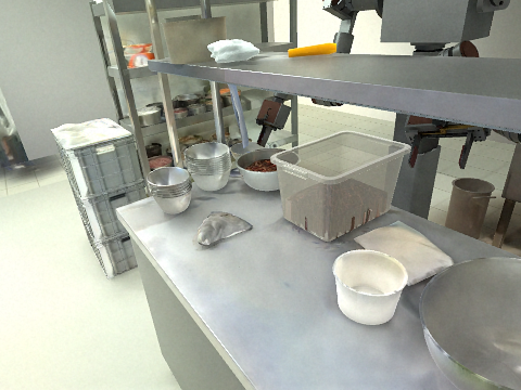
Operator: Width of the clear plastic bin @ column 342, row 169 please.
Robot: 34.6 centimetres
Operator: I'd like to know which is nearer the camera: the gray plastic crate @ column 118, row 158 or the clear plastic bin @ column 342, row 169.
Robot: The clear plastic bin
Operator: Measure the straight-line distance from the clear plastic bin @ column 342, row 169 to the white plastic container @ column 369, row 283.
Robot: 47.9 centimetres
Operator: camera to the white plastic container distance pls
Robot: 78.0 centimetres
